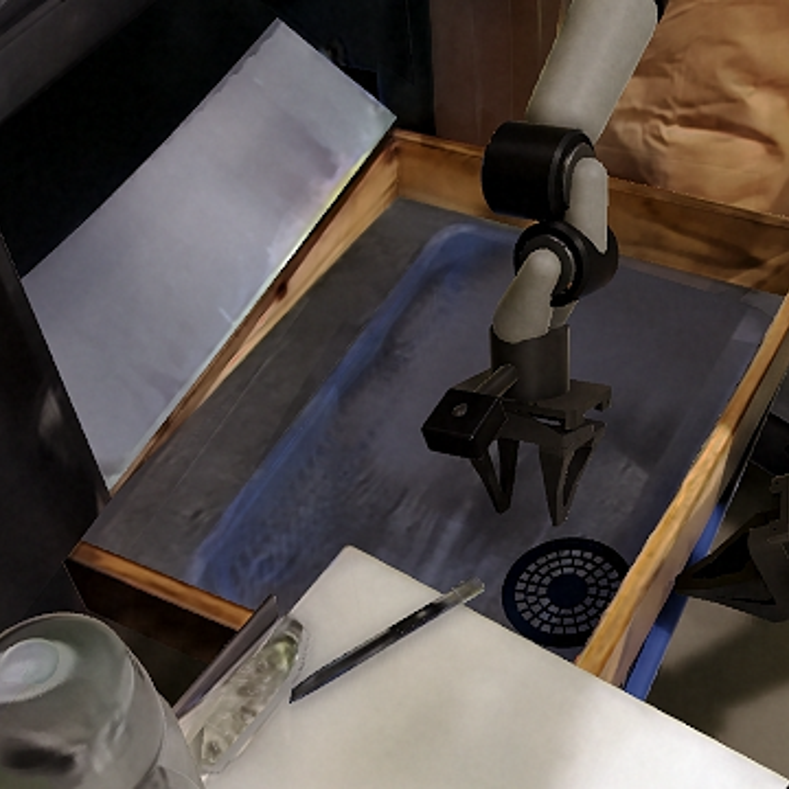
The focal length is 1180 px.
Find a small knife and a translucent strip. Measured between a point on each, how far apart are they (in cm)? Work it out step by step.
Small knife: at (378, 641), depth ~ 68.3 cm
Translucent strip: at (268, 671), depth ~ 66.5 cm
Offset across the image ~ 6.2 cm
Depth offset = 68.3 - 66.5 = 1.8 cm
Distance = sqrt(offset across the image**2 + depth offset**2) = sqrt(6.2**2 + 1.8**2) = 6.5 cm
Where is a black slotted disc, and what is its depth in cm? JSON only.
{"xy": [575, 590], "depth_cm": 87.7}
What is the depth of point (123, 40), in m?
1.013
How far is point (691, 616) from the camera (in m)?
1.150
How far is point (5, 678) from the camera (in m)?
0.404
